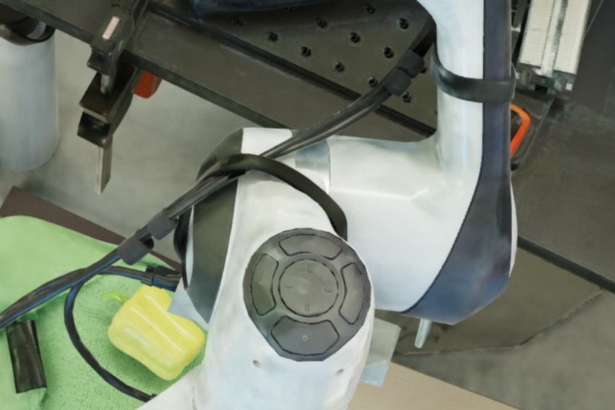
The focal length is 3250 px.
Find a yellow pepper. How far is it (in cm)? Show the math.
Pixel: (161, 349)
Endpoints: (112, 290), (187, 365)
Span in pixels = √((187 − 112)² + (365 − 290)²) = 106 px
True span ≈ 7.0 cm
Depth = focal length × true span / span in pixels = 3250 × 7.0 / 106 = 214.6 cm
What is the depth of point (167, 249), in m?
2.955
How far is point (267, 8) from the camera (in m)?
2.222
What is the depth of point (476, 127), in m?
1.770
